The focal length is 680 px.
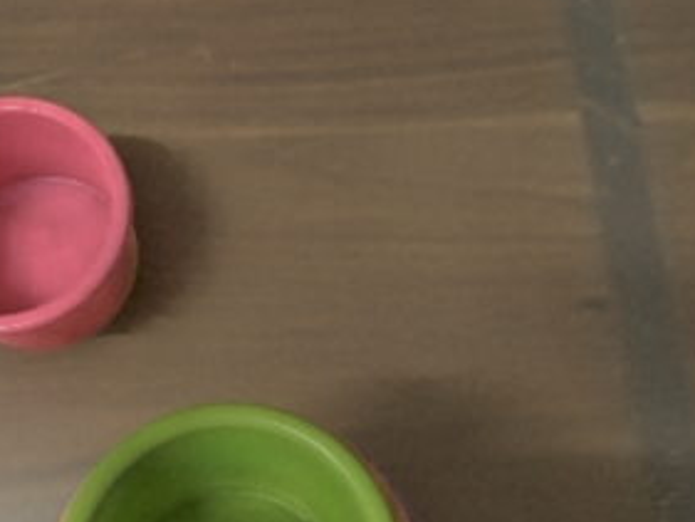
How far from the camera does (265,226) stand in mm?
222

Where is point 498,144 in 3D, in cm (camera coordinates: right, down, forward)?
(4.8, -3.7, 24.4)

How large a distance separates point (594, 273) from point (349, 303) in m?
0.08

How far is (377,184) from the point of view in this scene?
9.16 inches

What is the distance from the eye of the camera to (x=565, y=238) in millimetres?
235

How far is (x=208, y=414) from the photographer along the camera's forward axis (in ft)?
0.34

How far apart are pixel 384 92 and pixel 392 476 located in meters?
0.13

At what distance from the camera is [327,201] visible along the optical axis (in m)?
0.23

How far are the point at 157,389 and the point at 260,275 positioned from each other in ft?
0.16

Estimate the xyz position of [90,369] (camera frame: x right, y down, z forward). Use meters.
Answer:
(-0.080, 0.034, 0.198)

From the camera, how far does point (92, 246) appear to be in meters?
0.21

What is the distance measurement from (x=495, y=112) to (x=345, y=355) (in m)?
0.10

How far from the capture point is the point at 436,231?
230 millimetres

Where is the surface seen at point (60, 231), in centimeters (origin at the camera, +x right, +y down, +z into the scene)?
(-9.3, -0.9, 21.0)

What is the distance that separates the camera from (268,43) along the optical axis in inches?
9.69

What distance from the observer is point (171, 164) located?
0.23m
